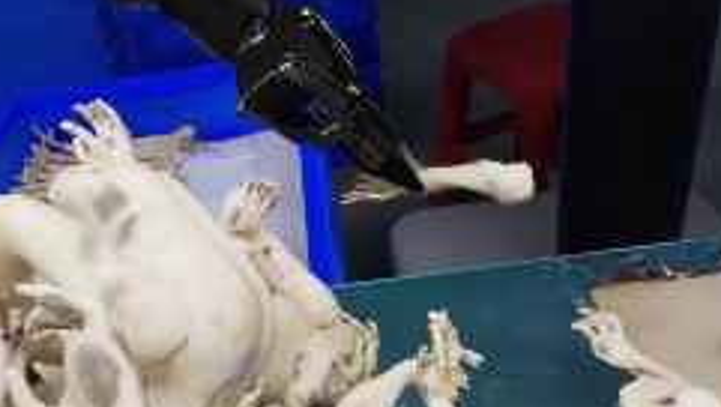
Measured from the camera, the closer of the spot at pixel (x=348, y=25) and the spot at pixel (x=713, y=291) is the spot at pixel (x=713, y=291).
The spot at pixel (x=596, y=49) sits 66.5 cm from the camera.
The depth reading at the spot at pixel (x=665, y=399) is 27.2 cm.
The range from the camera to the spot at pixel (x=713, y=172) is 160.3 cm.
